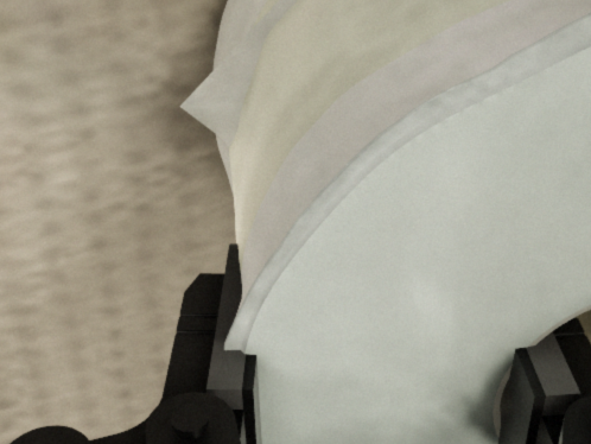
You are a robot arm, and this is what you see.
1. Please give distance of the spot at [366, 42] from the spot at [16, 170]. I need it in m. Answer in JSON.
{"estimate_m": 0.113}
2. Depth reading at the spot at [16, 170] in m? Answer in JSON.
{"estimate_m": 0.217}
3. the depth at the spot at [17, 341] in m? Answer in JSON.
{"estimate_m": 0.246}
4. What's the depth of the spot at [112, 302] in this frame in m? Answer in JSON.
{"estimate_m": 0.245}
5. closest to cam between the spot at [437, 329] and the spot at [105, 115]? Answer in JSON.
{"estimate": "spot at [437, 329]"}
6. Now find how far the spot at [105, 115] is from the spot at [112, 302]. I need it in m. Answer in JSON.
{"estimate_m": 0.056}
